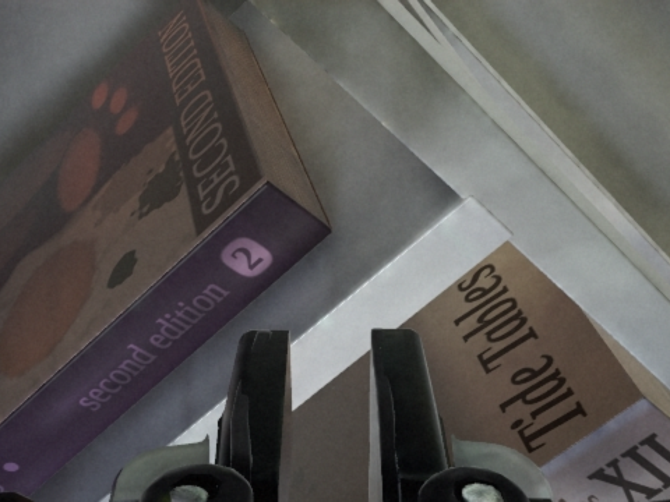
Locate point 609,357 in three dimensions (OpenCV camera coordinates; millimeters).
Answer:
(103, 40, 358)

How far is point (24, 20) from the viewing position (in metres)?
0.369

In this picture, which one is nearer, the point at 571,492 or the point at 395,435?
the point at 395,435

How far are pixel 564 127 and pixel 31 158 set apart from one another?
0.780 ft

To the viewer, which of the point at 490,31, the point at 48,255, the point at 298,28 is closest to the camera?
the point at 298,28

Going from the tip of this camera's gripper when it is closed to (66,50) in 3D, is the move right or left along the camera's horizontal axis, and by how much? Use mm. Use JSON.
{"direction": "left", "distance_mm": 108}

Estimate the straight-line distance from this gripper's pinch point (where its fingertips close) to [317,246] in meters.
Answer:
0.091

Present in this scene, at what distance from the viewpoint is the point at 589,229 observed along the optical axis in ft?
0.714

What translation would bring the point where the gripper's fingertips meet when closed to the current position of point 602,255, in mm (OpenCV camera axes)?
(62, -21, 77)

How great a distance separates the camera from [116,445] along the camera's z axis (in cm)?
24.4

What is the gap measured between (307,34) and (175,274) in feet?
0.246

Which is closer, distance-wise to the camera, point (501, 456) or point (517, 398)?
point (501, 456)

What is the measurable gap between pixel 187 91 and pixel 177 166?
0.035 m

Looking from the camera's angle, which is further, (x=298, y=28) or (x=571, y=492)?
(x=571, y=492)

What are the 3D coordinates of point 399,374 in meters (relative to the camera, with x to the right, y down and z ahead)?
(0.009, 0.016, 0.125)

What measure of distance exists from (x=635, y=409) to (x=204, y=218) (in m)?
0.190

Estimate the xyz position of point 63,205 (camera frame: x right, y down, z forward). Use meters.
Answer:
(-0.084, -0.014, 0.295)

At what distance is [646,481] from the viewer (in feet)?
1.204

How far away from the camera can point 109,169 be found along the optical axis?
0.286 metres

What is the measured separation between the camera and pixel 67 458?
253 millimetres

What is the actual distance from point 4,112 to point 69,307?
17.4cm

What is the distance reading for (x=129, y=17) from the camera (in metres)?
0.374

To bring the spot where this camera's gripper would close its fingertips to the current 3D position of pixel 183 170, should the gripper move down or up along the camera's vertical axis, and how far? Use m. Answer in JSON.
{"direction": "up", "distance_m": 0.044}

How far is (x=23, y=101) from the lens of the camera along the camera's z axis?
39.2 cm

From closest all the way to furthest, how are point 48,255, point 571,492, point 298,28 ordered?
point 298,28 < point 48,255 < point 571,492

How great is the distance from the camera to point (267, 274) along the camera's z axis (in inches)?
9.20

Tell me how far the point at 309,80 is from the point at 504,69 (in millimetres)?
155
